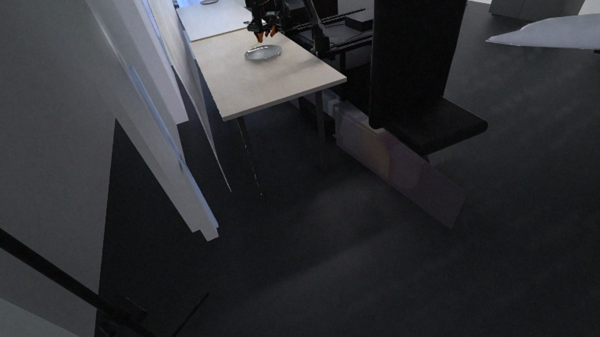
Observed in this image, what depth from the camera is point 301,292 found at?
143.0 cm

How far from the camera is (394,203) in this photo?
5.810ft

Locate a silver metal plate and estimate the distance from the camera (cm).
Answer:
(252,54), 193.7 cm

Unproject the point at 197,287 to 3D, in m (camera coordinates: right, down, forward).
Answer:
(-0.565, 0.655, 1.518)

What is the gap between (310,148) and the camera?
2292 millimetres

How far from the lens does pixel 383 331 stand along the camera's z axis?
4.110ft

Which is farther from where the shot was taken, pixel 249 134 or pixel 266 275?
pixel 249 134

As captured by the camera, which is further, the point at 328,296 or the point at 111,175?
the point at 111,175

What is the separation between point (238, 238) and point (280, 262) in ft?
1.08

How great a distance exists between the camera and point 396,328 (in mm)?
1258

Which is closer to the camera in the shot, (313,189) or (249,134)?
(313,189)

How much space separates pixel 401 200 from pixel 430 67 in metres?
0.82

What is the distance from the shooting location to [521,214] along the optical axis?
1604mm

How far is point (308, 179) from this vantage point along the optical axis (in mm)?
2026

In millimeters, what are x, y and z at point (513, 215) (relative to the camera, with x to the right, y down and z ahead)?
(1244, 275, 1606)

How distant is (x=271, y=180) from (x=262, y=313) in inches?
36.91

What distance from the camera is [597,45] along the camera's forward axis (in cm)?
129.6

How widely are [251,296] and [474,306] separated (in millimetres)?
1081
